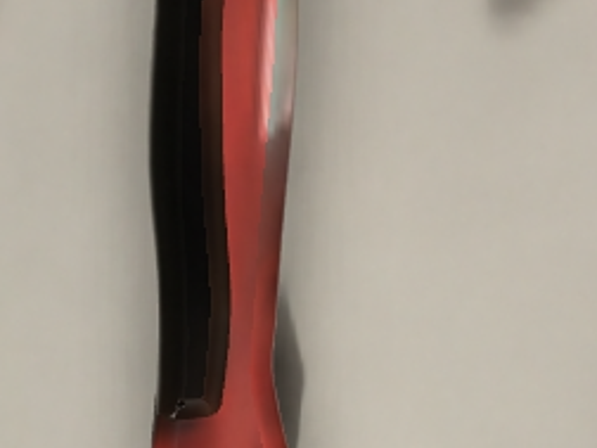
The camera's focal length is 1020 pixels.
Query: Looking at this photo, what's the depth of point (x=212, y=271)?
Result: 0.118 m or so.
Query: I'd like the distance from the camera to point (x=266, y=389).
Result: Around 0.121 m.
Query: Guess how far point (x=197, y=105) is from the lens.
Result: Approximately 0.118 m.
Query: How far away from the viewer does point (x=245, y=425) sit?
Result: Looks like 0.120 m.
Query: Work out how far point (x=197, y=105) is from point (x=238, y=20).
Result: About 0.011 m.
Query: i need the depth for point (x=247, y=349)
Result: Around 0.120 m.
